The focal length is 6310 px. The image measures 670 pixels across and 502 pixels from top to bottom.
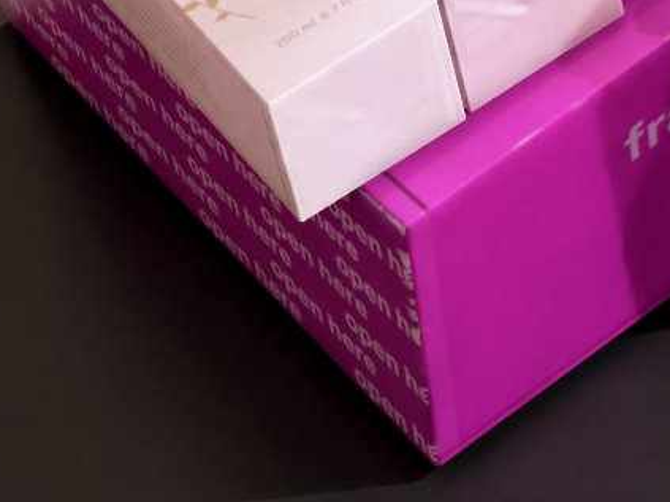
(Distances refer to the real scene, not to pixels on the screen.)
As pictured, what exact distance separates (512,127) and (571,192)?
0.113 feet

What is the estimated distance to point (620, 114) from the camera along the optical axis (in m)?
1.74

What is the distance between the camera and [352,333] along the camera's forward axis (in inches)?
70.40

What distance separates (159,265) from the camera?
185.1 centimetres

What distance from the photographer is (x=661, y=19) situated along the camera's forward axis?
173.6 centimetres

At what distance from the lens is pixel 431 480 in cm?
179.4

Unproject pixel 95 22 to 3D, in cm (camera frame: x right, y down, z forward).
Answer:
(-6.9, -6.6, 182.7)

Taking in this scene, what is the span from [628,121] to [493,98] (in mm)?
40

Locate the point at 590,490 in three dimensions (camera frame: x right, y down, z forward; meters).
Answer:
(0.072, 0.068, 1.785)

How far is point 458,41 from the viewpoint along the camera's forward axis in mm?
1705

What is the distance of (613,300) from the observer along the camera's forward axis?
5.885 ft

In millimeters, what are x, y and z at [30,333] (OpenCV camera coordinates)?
(-89, 24, 1844)

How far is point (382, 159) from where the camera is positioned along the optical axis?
1.72 metres

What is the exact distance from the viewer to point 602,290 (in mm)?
1787
